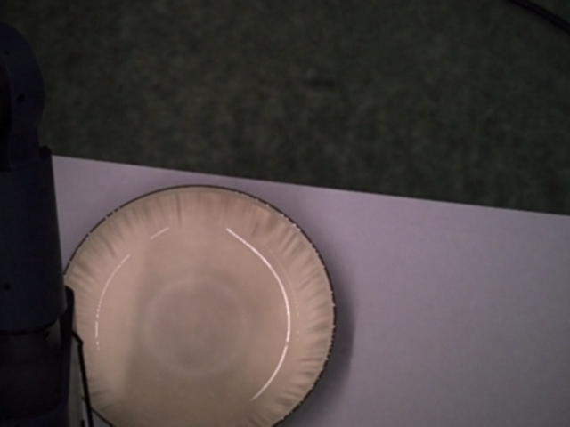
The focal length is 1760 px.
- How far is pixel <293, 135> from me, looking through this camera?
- 1.87 m
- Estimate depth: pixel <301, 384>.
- 1.12 m
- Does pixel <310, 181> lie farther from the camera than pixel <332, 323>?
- Yes
